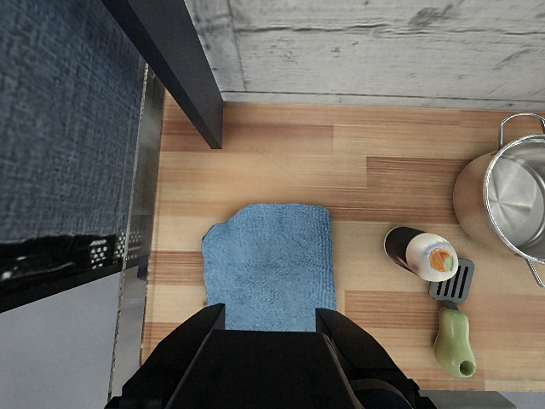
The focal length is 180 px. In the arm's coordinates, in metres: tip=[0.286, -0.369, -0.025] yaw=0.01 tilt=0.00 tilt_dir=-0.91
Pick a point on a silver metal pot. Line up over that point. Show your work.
Silver metal pot: pixel (491, 202)
Spot straight below the gripper: (271, 293)
Gap right in the picture ~ 0.195 m
Gap up in the picture ~ 0.076 m
Picture right, in the arm's axes = (cos(yaw), sin(yaw)) = (cos(0.01), sin(0.01)) = (1.000, 0.010)
Picture up, in the arm's axes = (-sin(yaw), cos(yaw)) = (-0.010, 1.000)
Move = gap right * picture right + gap up * picture up = 0.195 * (1.000, 0.010) + 0.076 * (-0.010, 1.000) = (0.194, 0.078) m
Target = tip + move = (0.286, -0.369) + (0.194, 0.078) = (0.480, -0.291) m
Distance to move = sqrt(0.194**2 + 0.078**2) = 0.209 m
Lined up to begin with (within 0.02 m)? 0.209 >= 0.02, so no
